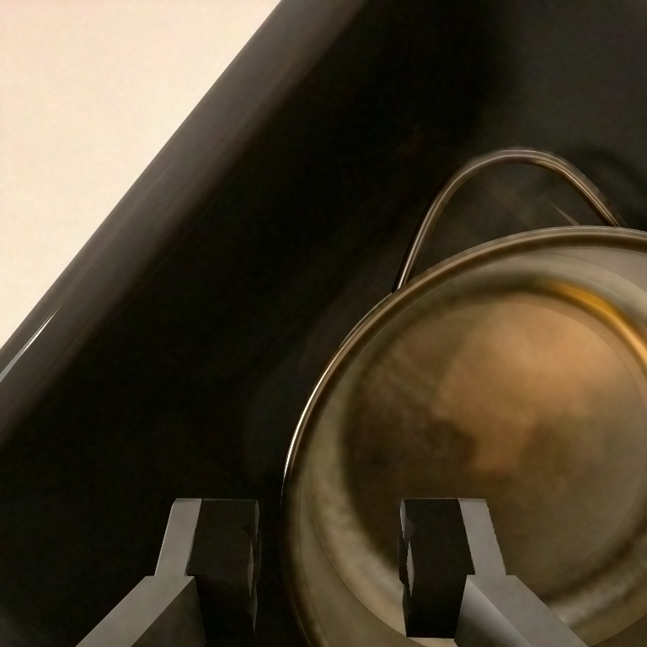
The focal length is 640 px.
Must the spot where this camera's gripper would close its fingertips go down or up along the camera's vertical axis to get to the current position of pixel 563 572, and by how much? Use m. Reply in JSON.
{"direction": "down", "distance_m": 0.037}

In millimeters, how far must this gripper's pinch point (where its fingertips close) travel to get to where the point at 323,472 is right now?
59

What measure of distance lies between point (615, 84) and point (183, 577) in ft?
0.417

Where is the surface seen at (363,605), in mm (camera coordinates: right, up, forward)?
(11, -76, 171)

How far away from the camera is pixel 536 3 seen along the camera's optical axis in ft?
0.424

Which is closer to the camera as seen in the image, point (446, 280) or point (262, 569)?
point (446, 280)

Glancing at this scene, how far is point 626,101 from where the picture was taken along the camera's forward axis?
13.6 cm

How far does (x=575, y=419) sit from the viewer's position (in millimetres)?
181

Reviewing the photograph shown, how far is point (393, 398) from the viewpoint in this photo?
0.590ft

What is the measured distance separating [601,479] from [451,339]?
60 mm

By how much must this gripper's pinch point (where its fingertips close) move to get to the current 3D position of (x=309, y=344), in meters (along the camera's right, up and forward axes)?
(-0.005, 0.030, 0.059)

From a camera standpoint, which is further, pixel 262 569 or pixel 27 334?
pixel 262 569

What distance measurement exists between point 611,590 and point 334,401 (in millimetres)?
96

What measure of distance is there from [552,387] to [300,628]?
0.096 m

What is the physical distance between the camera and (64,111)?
0.373 ft

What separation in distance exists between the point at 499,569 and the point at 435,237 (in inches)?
3.88

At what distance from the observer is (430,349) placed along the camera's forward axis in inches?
7.02

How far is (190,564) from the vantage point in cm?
10.0

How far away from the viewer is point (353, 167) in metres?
0.164

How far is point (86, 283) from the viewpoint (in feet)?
0.368

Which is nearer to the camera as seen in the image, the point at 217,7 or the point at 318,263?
the point at 217,7

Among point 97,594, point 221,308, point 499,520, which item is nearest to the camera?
point 97,594

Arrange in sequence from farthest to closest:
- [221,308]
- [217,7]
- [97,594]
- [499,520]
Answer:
[499,520]
[221,308]
[97,594]
[217,7]

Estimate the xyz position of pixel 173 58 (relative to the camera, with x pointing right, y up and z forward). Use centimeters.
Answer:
(-2.7, 4.7, 11.3)

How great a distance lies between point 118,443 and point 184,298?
47 mm

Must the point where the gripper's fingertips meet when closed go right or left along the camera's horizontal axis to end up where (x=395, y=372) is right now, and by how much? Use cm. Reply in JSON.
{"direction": "right", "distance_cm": 1.9}

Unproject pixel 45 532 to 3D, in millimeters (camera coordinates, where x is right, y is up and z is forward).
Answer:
(-58, -44, 133)
